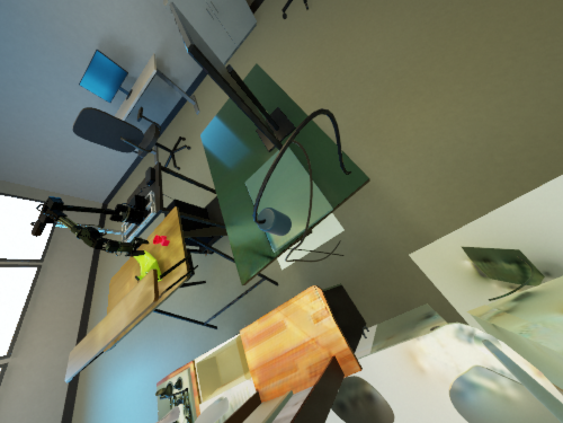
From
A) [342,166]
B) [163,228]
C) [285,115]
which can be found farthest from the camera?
[163,228]

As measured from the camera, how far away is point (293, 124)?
751mm

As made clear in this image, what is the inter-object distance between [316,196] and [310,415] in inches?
19.95

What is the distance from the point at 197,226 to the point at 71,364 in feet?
3.163

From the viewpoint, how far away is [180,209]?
4.848 ft

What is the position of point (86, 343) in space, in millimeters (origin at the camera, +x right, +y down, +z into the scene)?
(-904, 608, 779)

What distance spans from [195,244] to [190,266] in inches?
33.99

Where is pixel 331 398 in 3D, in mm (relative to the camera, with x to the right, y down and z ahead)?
(116, 431, 393)

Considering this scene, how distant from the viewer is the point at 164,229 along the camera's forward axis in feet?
3.092

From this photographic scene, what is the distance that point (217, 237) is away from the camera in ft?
5.120

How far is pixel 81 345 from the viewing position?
798 mm

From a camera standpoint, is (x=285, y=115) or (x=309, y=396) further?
(x=285, y=115)

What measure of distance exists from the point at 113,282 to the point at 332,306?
1387mm

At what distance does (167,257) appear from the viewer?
851mm

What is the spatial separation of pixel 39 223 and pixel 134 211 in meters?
0.362

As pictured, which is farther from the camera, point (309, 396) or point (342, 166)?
point (342, 166)

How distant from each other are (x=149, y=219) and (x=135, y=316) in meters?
0.611

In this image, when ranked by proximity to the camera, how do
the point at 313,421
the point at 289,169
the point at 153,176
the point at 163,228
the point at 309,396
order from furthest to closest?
the point at 153,176, the point at 163,228, the point at 289,169, the point at 309,396, the point at 313,421

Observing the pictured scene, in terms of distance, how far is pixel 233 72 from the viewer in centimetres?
55.9

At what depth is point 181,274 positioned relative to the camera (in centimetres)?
75.0

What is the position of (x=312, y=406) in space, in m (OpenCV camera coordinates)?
(0.062, 0.389, 0.340)

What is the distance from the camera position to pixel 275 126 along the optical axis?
771mm

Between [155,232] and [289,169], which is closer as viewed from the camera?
[289,169]
